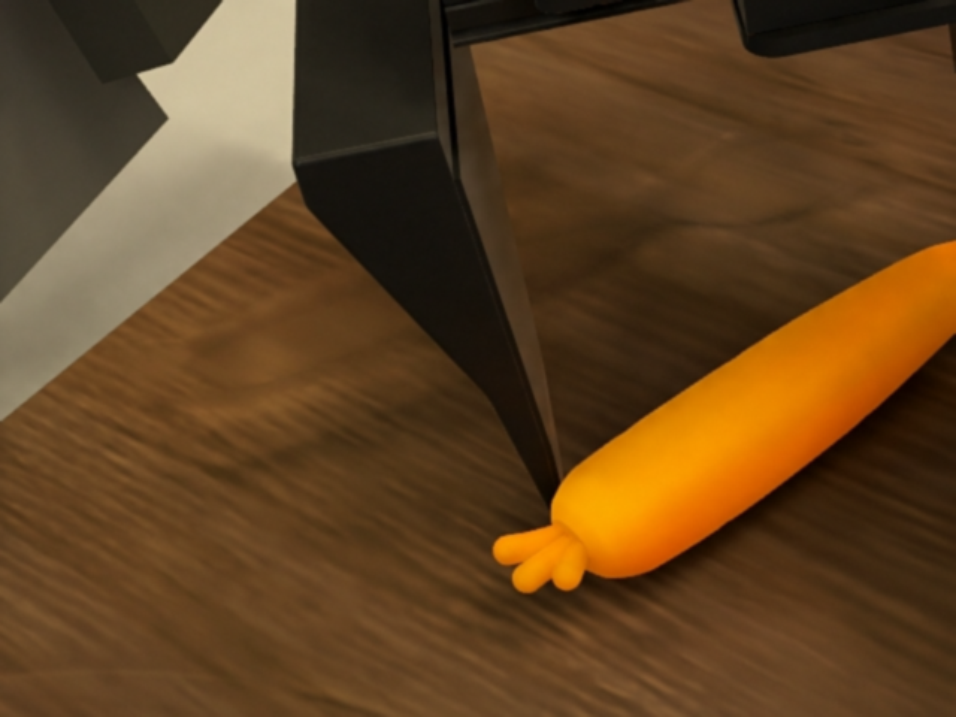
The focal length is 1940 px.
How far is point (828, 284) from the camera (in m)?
0.35
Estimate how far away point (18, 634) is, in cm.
32.5
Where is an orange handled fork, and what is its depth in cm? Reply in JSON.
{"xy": [807, 378], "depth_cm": 30.8}
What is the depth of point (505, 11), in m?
0.26
